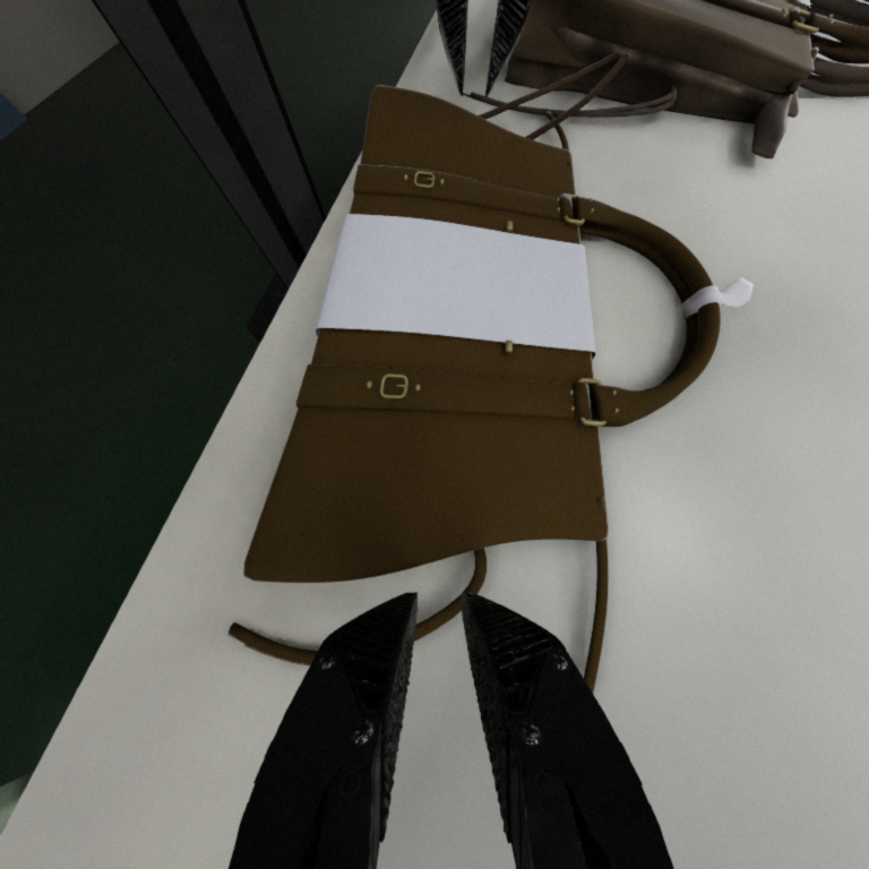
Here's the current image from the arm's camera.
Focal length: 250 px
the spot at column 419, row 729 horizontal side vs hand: left
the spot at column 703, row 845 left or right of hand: right
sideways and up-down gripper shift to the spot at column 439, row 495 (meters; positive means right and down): 0.000, -0.049
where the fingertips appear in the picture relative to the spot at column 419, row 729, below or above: above
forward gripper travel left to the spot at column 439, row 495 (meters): 0.020
